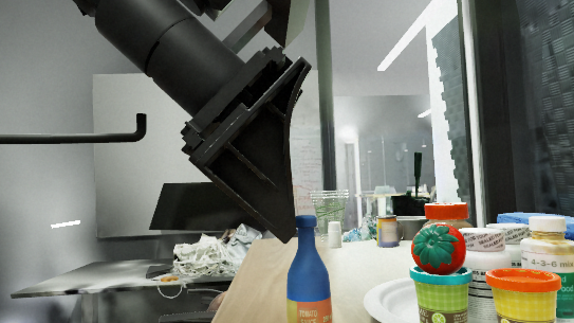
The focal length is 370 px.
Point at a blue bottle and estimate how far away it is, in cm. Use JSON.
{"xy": [300, 282], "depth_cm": 25.8}
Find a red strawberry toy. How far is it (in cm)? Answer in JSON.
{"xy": [428, 244], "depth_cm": 30.3}
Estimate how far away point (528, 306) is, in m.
0.267
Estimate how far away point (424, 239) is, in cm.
30.6
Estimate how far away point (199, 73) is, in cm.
25.0
